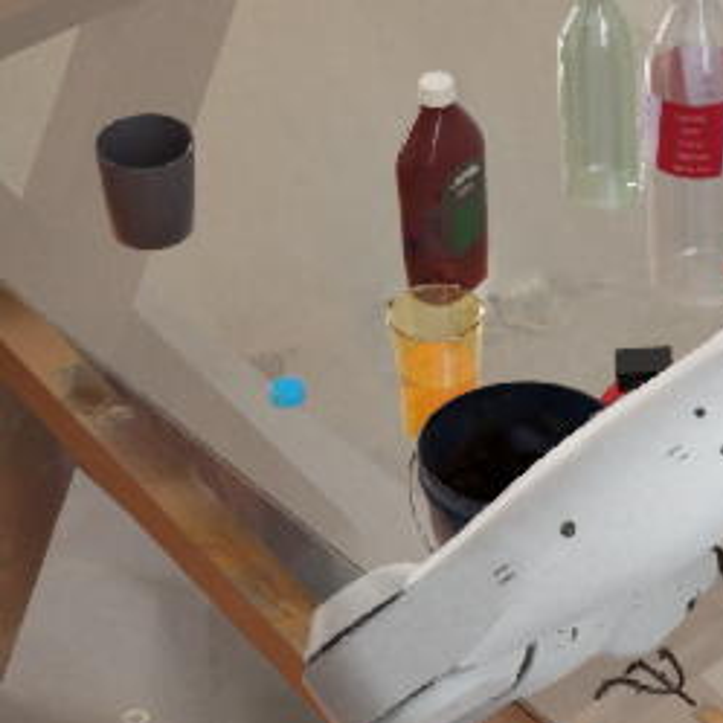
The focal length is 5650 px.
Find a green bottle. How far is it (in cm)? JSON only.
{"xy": [614, 164], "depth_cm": 486.8}
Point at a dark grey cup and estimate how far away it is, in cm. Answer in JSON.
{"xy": [152, 169], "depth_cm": 481.2}
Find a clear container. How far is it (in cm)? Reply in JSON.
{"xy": [707, 169], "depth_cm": 469.2}
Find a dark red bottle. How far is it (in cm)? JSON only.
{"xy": [439, 225], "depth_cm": 474.6}
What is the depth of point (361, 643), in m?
3.677
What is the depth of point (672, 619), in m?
4.054
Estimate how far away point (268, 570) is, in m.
5.053
